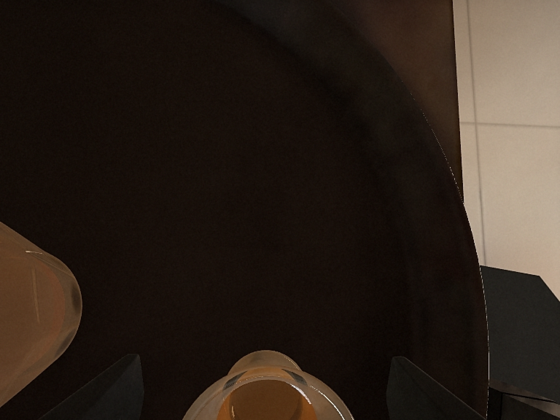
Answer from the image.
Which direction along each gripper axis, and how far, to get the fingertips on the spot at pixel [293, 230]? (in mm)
11 millimetres to the right, then 4 millimetres up, then 76 millimetres forward

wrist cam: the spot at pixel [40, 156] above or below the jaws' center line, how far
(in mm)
33 millimetres up

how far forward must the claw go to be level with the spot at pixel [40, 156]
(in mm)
92 millimetres

